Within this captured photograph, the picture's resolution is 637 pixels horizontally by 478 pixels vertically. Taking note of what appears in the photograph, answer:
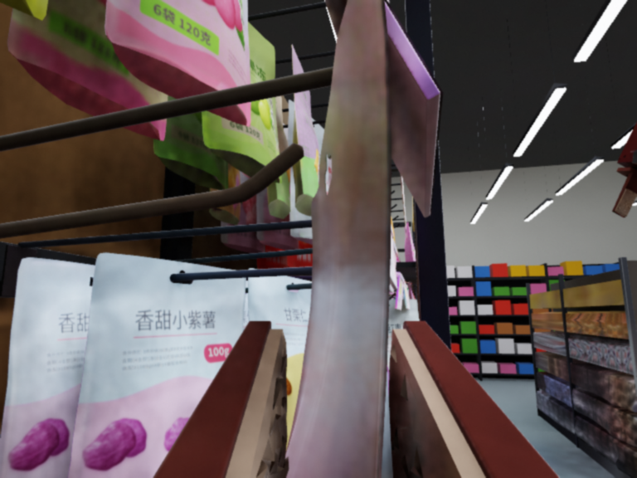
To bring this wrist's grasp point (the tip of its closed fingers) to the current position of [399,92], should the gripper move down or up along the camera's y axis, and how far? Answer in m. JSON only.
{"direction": "up", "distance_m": 0.055}

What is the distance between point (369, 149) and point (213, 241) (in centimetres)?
66.3

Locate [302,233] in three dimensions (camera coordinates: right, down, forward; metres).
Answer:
(-0.024, -0.008, 0.634)

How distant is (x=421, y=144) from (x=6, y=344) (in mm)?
380

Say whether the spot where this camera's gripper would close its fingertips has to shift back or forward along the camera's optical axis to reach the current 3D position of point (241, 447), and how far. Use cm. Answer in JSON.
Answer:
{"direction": "back", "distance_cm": 3.0}

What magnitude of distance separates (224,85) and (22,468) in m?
0.259

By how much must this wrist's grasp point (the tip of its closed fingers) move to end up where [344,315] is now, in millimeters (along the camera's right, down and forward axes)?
(2, -10, 13)

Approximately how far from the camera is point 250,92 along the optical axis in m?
0.131

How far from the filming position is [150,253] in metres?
0.525

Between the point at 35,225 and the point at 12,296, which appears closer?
the point at 35,225

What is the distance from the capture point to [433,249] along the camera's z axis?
1.549 ft

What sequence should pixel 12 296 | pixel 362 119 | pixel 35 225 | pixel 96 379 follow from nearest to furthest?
pixel 362 119 → pixel 35 225 → pixel 96 379 → pixel 12 296

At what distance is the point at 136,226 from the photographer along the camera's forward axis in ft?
1.641

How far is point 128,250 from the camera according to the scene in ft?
1.587

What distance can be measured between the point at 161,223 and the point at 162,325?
0.304m

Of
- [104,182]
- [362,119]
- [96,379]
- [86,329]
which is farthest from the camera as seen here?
[104,182]

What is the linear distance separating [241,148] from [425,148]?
33.3 centimetres

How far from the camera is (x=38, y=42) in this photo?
0.797 feet

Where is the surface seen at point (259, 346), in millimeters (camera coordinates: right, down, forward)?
(-8, 14, 56)

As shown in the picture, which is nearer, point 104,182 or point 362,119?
point 362,119

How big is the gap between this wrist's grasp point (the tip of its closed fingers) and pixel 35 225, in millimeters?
127

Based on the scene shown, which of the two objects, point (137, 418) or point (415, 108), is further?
point (137, 418)

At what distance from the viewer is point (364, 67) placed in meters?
0.061

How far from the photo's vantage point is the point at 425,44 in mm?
517

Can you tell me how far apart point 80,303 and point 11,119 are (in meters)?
0.181

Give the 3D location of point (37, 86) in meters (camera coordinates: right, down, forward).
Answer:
(-0.251, -0.136, 0.374)

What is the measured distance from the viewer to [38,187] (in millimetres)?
370
